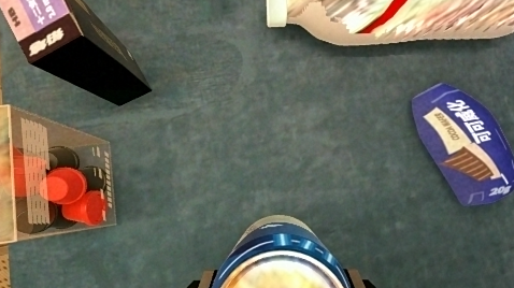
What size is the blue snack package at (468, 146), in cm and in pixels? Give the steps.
Real size ≈ 12.1 cm
Edges: (433, 87), (499, 198)
Size in the image = √((499 - 433)² + (198 - 87)²) = 129 px
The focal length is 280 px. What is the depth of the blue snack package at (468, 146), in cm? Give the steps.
Distance = focal length × real size / size in the image = 280 × 12.1 / 129 = 26.3 cm
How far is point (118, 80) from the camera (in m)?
0.236
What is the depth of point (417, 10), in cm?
23.1
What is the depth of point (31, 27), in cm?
17.3
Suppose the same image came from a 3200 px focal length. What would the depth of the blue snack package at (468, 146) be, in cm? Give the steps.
Distance = focal length × real size / size in the image = 3200 × 12.1 / 129 = 300.2 cm
